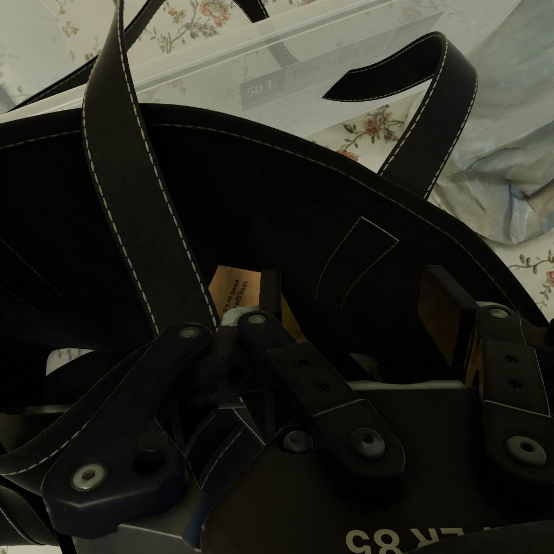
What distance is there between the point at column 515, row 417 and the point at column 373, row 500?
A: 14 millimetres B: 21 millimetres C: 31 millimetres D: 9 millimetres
C
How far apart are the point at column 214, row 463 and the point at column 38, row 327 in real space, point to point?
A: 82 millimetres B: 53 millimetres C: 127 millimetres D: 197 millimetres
D
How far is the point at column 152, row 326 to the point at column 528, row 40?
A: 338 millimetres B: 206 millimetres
A
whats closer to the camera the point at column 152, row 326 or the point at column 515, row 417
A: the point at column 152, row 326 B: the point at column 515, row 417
B
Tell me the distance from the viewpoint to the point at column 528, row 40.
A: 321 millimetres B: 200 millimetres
A
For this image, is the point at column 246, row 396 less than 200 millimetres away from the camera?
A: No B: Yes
B
